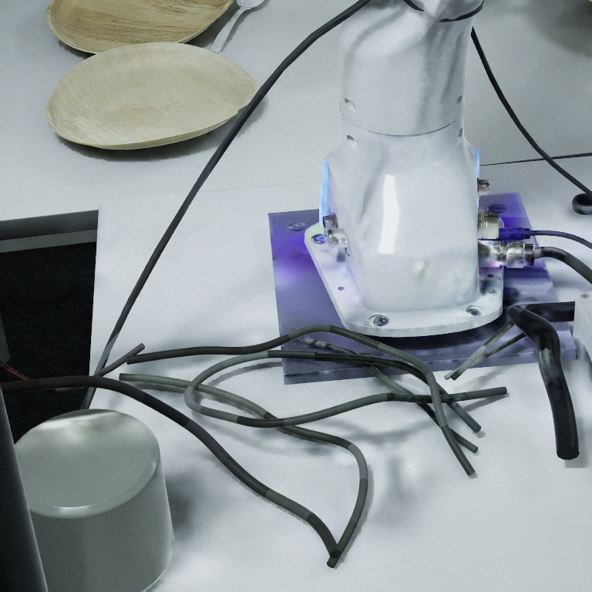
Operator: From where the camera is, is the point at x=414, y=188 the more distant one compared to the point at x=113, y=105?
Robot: No.
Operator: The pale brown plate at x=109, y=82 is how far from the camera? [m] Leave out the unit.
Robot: 1.67
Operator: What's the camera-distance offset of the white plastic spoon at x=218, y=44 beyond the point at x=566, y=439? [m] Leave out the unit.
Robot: 0.66
